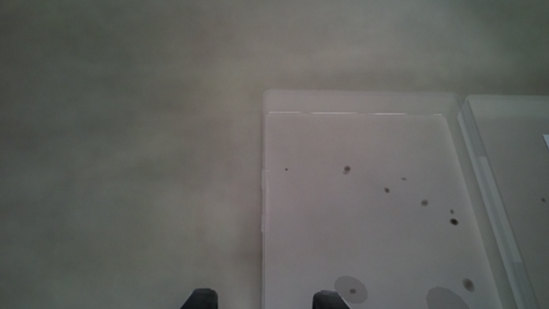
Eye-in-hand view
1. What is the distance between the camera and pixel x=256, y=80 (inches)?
~9.1 inches.
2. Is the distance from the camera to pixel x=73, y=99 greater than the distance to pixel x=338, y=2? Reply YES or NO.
NO.
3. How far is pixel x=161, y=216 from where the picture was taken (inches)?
~7.3 inches.
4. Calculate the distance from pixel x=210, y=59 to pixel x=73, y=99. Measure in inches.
~2.8 inches.
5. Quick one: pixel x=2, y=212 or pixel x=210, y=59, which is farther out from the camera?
Pixel x=210, y=59.
